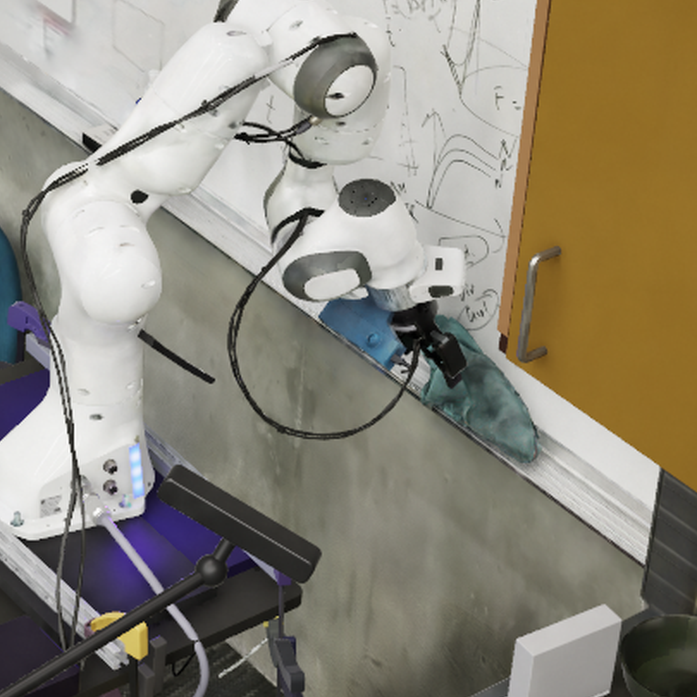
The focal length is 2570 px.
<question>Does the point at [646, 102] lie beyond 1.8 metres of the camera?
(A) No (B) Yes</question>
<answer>B</answer>
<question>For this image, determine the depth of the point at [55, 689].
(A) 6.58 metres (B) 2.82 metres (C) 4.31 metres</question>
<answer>B</answer>
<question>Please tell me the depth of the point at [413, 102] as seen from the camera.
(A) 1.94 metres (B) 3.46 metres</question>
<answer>B</answer>
